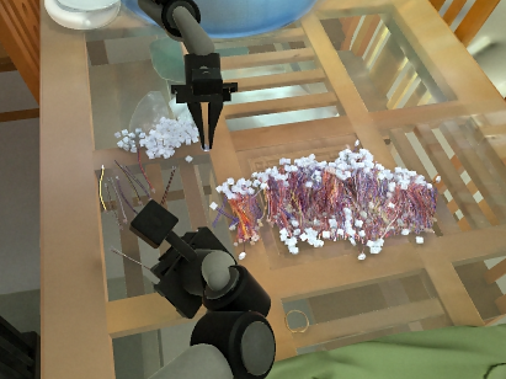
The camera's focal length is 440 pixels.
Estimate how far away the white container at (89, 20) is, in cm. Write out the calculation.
Physical size: about 14.7 cm
Edge pixels: (44, 5), (115, 17)
Size in pixels = sqrt((115 - 44)^2 + (17 - 5)^2) = 72 px
Depth = focal length * physical size / size in pixels = 440 * 14.7 / 72 = 89.8 cm
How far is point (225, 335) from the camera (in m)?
0.38
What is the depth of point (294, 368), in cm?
53.2
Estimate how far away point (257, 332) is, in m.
0.39
